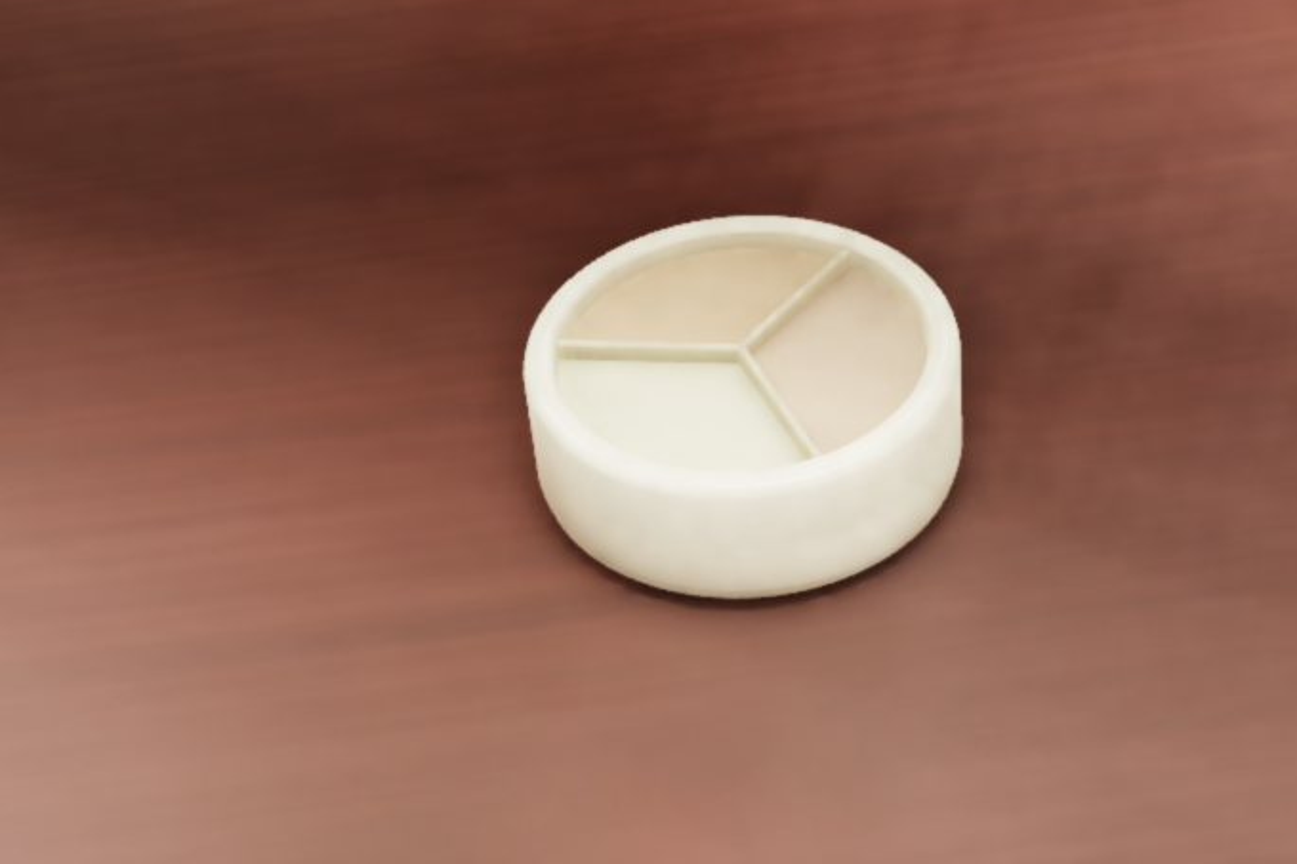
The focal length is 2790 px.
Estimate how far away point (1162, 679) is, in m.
0.267
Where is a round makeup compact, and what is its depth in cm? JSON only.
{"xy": [817, 367], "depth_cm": 28.1}
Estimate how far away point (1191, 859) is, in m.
0.251
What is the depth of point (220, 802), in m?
0.265
